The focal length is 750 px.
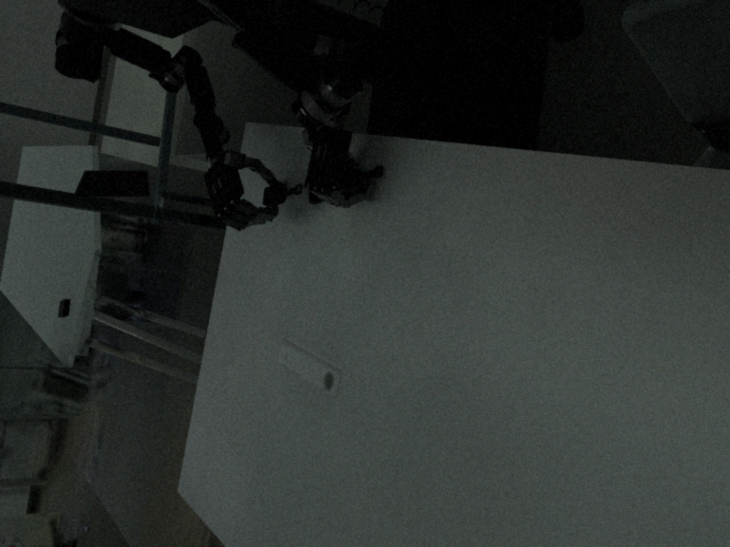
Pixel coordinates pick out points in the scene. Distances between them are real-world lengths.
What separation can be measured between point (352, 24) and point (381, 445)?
107.6 cm

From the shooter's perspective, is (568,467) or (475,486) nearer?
(568,467)

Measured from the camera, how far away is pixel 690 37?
101.4 cm

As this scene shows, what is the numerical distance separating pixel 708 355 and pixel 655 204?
255 mm

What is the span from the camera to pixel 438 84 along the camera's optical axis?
214.8cm

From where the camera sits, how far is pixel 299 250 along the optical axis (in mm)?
2050

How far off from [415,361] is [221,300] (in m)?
0.965

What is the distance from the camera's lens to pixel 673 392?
1144 mm

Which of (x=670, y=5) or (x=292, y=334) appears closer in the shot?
(x=670, y=5)

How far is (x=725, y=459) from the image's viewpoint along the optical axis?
1.071 meters

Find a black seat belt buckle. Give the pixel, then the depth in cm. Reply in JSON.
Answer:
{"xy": [276, 192], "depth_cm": 199.6}

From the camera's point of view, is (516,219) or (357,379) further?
(357,379)

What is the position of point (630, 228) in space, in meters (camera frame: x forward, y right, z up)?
(1.234, 0.439, 0.075)

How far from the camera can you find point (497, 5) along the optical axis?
79.38 inches

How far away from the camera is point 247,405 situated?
2.191 meters

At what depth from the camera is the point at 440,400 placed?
1549mm

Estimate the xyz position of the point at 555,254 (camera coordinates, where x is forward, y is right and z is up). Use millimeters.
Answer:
(1351, 345, 35)

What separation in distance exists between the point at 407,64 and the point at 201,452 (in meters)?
1.364
